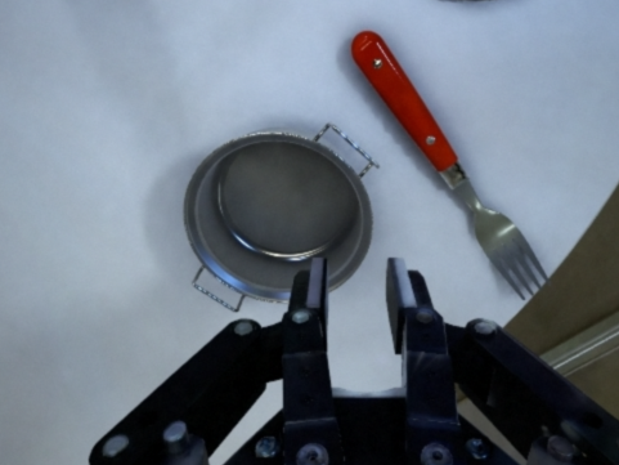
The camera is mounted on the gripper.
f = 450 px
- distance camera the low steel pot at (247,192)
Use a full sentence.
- In this image, the depth of the low steel pot at (247,192) is roughly 27.7cm.
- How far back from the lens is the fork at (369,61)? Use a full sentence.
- By my estimate, the fork at (369,61) is 22.6cm from the camera.
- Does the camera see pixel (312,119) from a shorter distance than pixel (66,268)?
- yes
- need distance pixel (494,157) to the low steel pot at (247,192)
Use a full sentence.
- Going straight from pixel (494,157) to the low steel pot at (247,192) covers 14.9cm.
